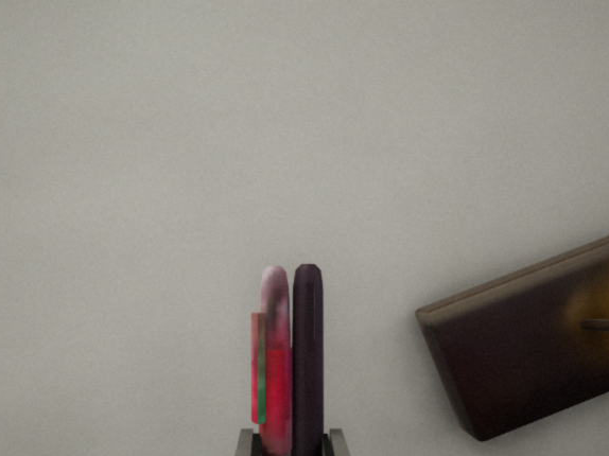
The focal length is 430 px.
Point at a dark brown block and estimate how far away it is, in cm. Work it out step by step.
Pixel: (523, 372)
Edges: (515, 271), (568, 408)
Size in the image = sqrt((568 - 515)**2 + (408 - 271)**2) = 147 px
Real size ~ 5.9 cm
Distance from the camera = focal length * real size / size in the image = 430 * 5.9 / 147 = 17.3 cm
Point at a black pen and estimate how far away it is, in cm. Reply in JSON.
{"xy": [306, 432], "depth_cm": 14.0}
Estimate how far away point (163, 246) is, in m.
0.206
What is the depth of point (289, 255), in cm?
20.6
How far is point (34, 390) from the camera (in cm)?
19.9
